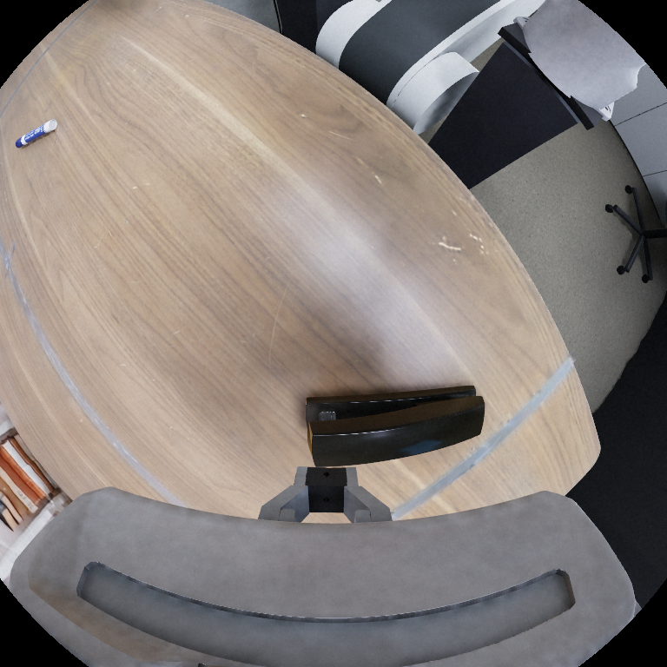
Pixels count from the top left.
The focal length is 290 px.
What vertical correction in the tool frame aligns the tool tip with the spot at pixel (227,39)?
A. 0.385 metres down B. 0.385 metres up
B. 0.385 metres up
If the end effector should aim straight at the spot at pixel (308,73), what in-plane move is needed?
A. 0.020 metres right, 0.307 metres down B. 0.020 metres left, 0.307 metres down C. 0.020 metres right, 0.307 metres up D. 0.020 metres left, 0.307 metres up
D. 0.020 metres left, 0.307 metres up
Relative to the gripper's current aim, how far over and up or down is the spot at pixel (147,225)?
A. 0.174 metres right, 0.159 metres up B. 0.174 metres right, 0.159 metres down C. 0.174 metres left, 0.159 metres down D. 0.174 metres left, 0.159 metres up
D. 0.174 metres left, 0.159 metres up
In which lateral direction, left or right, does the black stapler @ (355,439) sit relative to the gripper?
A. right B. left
A. right
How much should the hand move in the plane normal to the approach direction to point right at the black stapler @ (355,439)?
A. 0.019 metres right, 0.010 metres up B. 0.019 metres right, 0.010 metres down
B. 0.019 metres right, 0.010 metres down
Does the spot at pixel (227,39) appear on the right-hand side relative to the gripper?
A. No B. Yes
A. No
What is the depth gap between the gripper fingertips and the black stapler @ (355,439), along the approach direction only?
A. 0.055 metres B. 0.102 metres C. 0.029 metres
A. 0.055 metres
